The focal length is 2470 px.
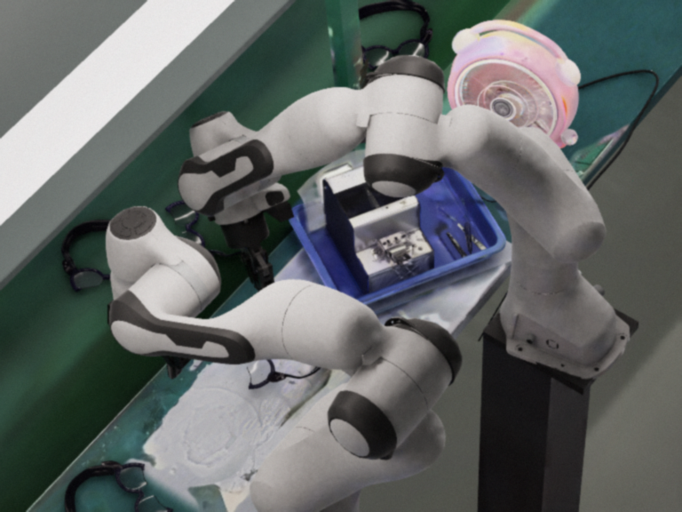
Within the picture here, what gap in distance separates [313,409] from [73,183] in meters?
0.493

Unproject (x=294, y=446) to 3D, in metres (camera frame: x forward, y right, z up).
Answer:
(3.578, -0.068, -0.276)

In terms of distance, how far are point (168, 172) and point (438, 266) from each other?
0.531m

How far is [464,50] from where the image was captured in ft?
14.081

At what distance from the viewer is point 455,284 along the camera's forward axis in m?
4.273

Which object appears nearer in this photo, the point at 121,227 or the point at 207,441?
the point at 121,227

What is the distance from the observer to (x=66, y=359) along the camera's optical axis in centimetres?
419.8

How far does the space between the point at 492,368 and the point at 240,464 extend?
1.661ft

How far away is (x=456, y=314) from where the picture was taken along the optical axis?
4.234m

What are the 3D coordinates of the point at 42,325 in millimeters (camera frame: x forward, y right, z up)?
(4243, -513, -120)

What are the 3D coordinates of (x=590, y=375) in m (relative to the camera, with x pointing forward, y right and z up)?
(4.126, 0.418, -0.200)

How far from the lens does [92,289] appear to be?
4.289 m

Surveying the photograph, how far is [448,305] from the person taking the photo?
424.6cm

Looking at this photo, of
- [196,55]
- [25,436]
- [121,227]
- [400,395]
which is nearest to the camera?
[400,395]

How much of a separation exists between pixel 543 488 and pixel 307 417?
0.931 metres

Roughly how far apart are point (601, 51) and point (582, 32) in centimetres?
5.8

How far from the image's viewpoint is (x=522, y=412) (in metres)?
4.323

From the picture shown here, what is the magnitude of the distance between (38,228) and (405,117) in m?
0.569

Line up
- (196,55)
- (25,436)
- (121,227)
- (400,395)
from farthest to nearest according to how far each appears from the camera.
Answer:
(25,436), (196,55), (121,227), (400,395)

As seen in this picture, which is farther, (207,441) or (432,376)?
(207,441)

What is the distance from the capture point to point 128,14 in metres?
3.903

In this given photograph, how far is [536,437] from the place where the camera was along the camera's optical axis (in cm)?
435.0

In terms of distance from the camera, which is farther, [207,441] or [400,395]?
[207,441]
